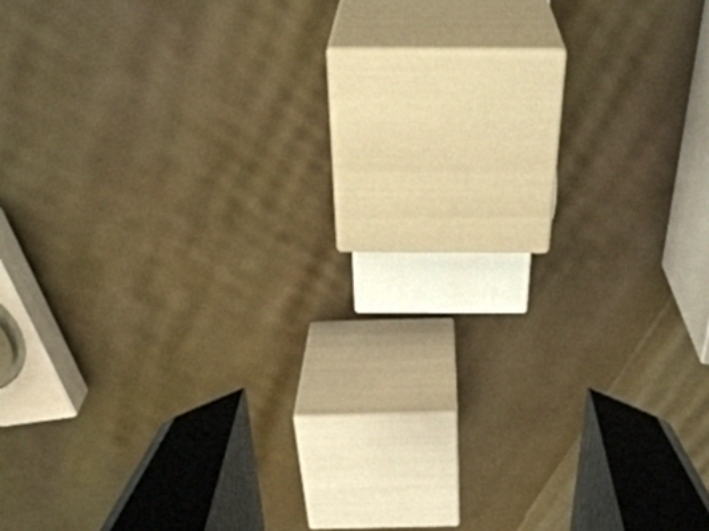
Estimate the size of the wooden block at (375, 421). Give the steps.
Real span ≈ 3.9 cm
Edges: (373, 319), (378, 526)
Span in pixels = √((378 - 373)² + (526 - 319)²) = 207 px
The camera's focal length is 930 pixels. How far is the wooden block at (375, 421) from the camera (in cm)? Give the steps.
Depth = focal length · real span / span in pixels = 930 · 3.9 / 207 = 17.5 cm
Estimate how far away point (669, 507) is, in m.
0.102
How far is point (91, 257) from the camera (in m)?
0.174
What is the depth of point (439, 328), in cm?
17.8
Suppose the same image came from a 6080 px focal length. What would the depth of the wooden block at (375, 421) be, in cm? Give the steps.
Depth = focal length · real span / span in pixels = 6080 · 3.9 / 207 = 114.6 cm
